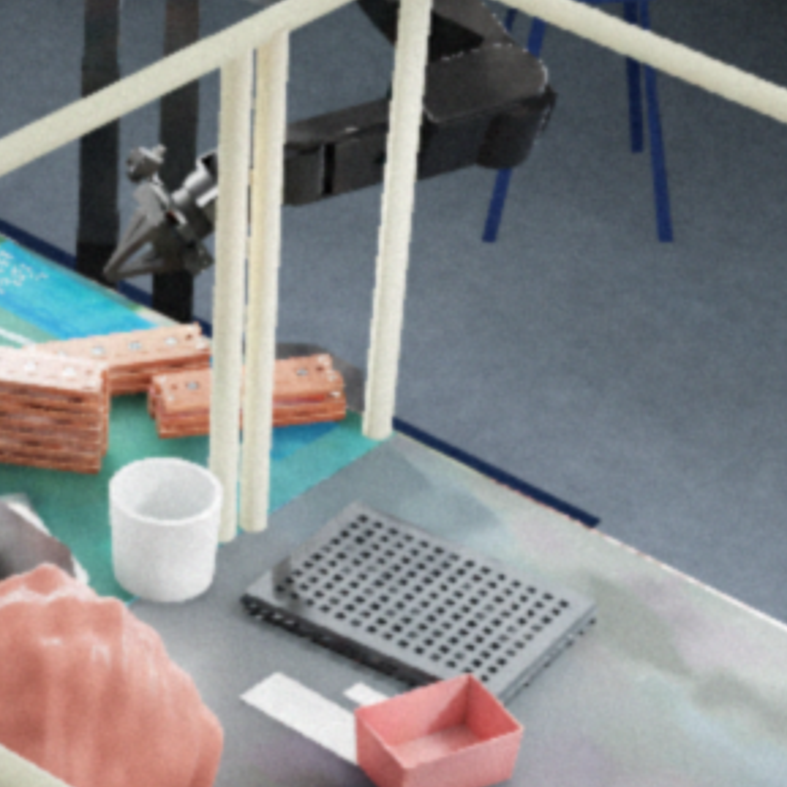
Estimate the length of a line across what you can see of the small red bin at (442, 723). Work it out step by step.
Physical size ≈ 15.2 cm
Edge pixels: (359, 767), (514, 716)
Size in pixels = √((514 - 359)² + (767 - 716)²) = 163 px
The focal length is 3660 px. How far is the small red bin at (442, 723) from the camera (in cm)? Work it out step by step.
Depth = focal length × physical size / size in pixels = 3660 × 15.2 / 163 = 341.3 cm
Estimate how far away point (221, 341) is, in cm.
354.1
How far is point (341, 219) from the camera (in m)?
5.711
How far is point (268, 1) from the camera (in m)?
3.727
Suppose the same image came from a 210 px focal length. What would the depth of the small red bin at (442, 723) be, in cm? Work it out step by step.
Depth = focal length × physical size / size in pixels = 210 × 15.2 / 163 = 19.6 cm
